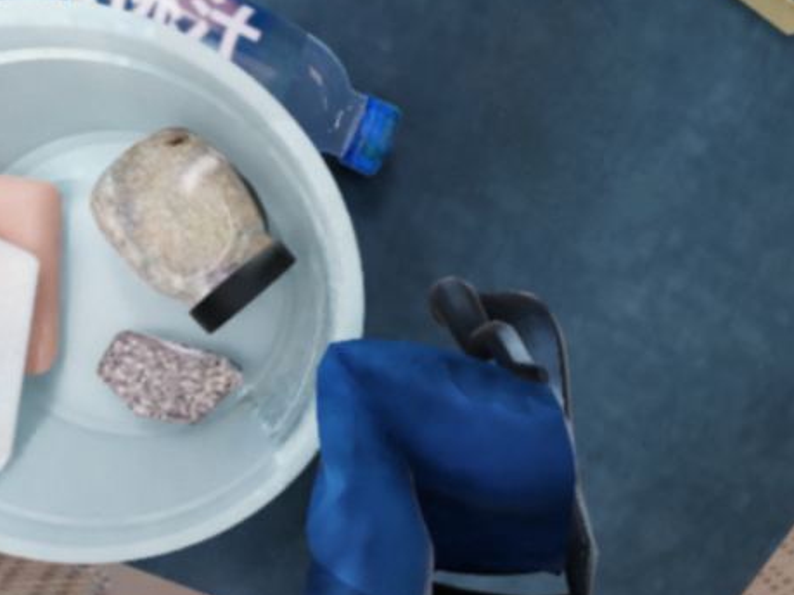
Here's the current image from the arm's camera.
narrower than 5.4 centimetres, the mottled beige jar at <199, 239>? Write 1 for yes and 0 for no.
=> 0
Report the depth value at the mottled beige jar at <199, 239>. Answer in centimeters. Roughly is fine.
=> 26
